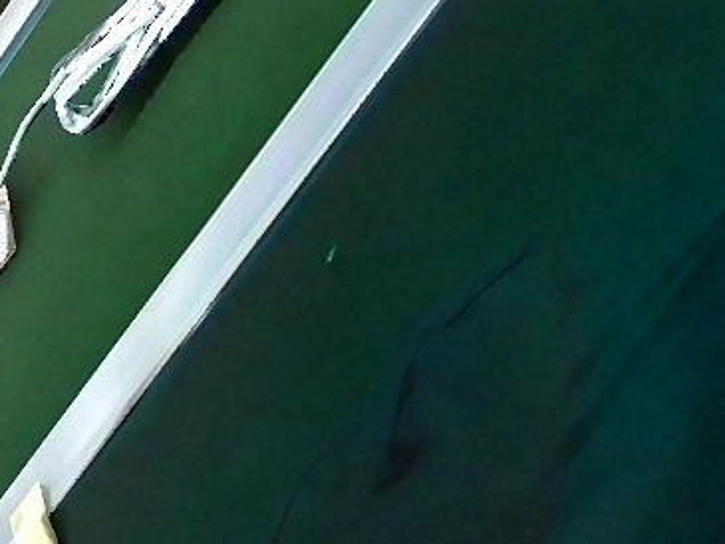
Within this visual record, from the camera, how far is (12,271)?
64.8cm

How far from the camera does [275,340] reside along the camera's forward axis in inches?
17.70

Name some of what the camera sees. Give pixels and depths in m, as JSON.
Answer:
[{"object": "metal rail", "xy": [108, 406], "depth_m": 0.512}]

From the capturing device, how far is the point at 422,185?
0.424 metres

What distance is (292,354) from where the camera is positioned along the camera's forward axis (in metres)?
0.438

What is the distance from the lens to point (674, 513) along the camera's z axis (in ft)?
0.970

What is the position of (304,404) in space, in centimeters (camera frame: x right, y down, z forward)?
(-1.7, 4.1, 42.2)

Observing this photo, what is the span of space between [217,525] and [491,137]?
149mm

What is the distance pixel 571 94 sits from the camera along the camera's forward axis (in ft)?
1.270

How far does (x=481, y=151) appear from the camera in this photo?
1.338 feet

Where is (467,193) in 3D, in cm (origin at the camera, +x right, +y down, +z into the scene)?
(3.2, -2.3, 40.4)

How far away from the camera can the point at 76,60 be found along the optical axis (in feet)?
2.007
